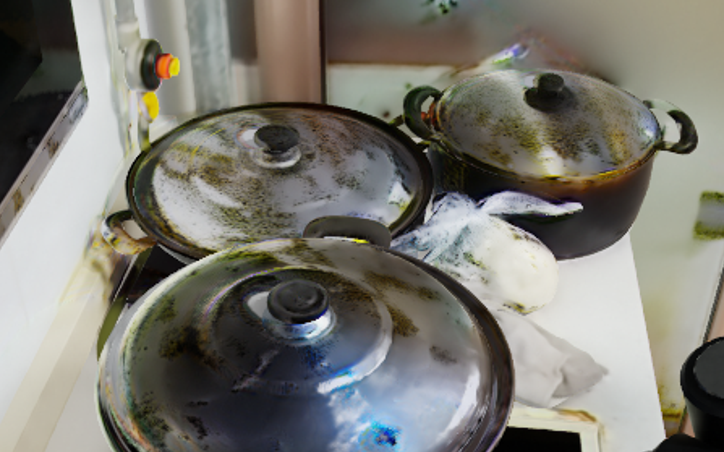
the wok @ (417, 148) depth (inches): 47.8
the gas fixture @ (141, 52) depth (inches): 44.4
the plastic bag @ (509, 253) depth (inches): 43.2
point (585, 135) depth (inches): 45.5
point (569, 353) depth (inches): 41.3
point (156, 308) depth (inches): 29.7
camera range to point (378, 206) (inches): 43.2
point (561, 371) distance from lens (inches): 40.5
